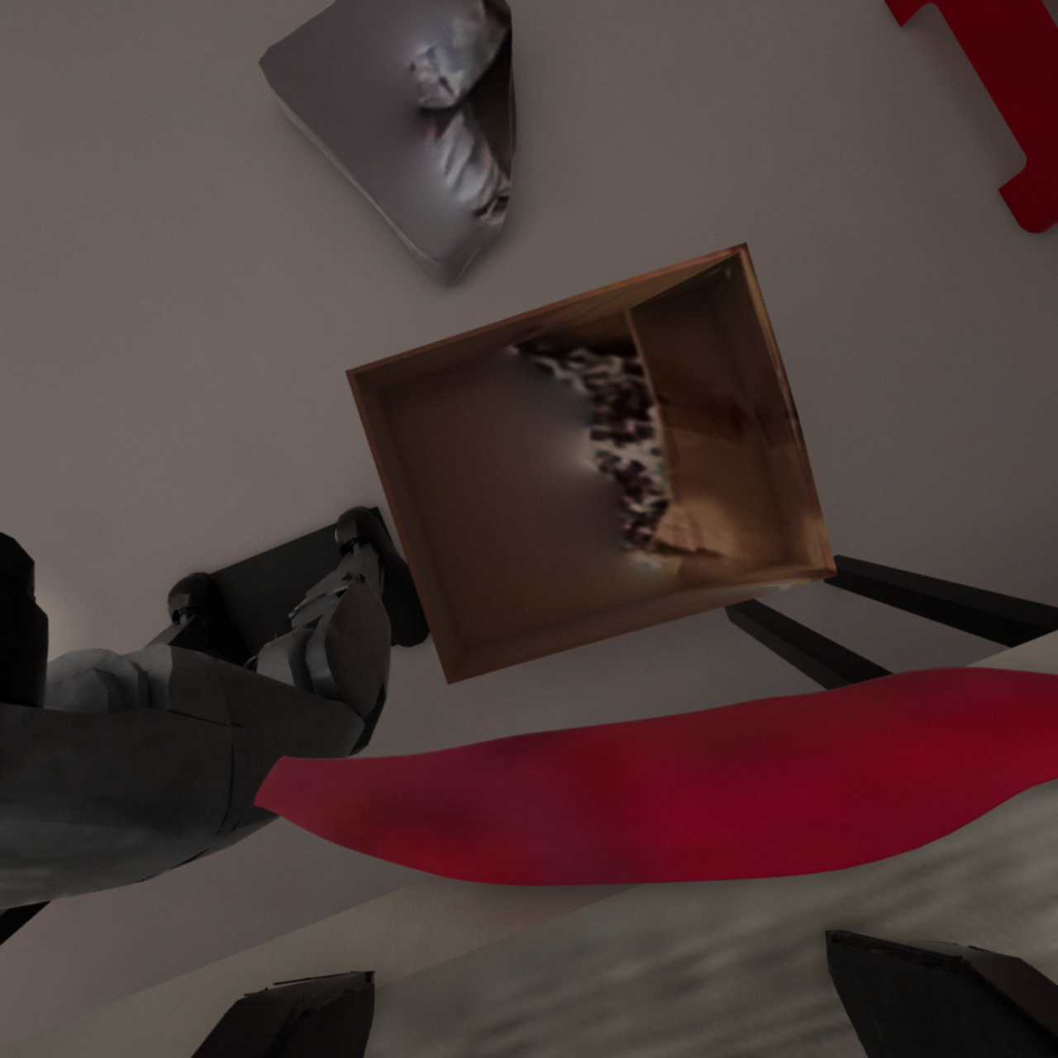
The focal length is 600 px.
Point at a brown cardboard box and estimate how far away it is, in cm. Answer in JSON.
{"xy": [652, 443], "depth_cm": 63.0}
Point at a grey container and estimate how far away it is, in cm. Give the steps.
Location: (445, 197)
Endpoints: (347, 177), (511, 28)
Size in the image = √((511 - 347)² + (177 - 28)²) = 222 px
Real size ≈ 25.5 cm
Distance = focal length · real size / size in the image = 600 · 25.5 / 222 = 68.9 cm
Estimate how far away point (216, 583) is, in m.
0.825
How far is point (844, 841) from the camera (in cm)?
7.2
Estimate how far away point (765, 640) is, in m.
0.694
